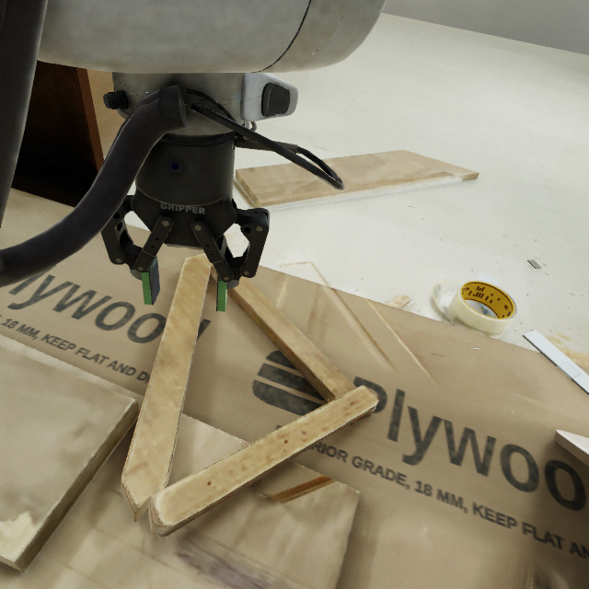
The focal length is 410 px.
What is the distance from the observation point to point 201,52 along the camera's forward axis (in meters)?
0.15

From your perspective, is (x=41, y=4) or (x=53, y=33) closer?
(x=41, y=4)

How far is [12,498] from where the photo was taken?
0.29 meters

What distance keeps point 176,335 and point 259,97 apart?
25.0 centimetres

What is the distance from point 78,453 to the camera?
0.32 m

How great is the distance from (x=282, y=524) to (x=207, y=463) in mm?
79

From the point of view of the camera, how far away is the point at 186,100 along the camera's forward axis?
0.811 ft

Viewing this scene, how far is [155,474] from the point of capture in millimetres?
312

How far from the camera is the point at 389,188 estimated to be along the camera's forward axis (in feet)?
2.96

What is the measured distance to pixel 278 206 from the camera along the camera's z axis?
791mm

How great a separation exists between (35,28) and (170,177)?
0.620ft

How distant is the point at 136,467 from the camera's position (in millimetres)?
313

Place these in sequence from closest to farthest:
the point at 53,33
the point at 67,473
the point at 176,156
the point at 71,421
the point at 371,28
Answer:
the point at 53,33, the point at 371,28, the point at 176,156, the point at 67,473, the point at 71,421

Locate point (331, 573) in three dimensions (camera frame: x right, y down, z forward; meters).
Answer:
(0.027, 0.204, 0.297)

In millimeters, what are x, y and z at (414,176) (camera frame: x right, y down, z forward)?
(279, -275, 948)

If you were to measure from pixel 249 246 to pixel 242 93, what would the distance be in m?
0.12

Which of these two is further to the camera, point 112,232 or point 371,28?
point 112,232
